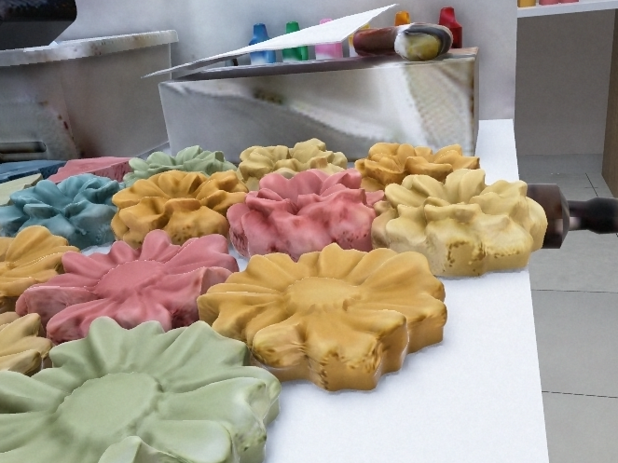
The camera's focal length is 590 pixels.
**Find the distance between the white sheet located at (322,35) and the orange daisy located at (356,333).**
~0.171 m

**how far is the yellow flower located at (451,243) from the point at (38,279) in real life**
~0.119 m

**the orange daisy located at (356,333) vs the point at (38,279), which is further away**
the point at (38,279)

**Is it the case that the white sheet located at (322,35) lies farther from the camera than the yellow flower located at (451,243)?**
yes

